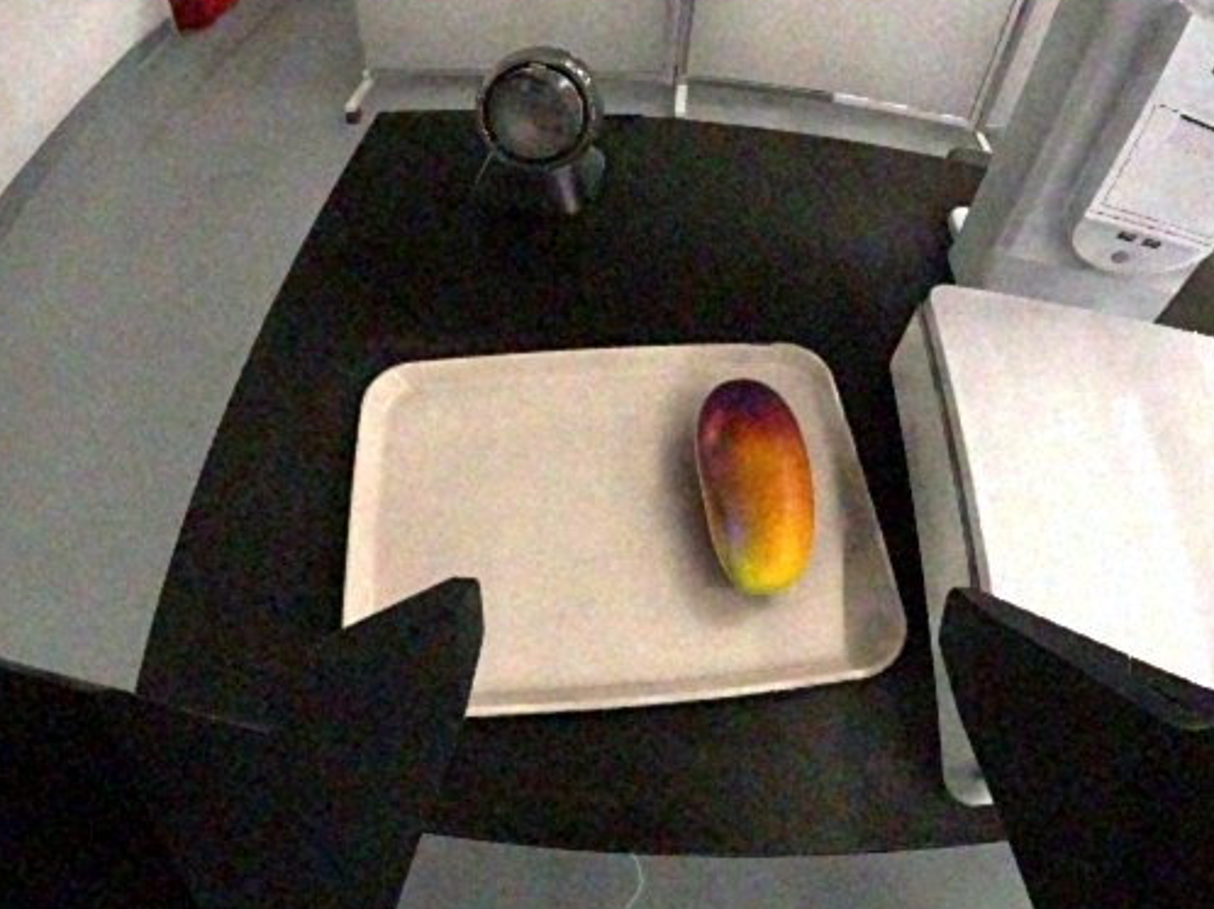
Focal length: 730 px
Ignore everything else; how wide is the mango at [776, 534]? Measure in inches. Number only.
=> 2.4
Figure out whether the black barcode scanner at [539, 123] or the mango at [776, 534] is nearer the camera.
=> mango
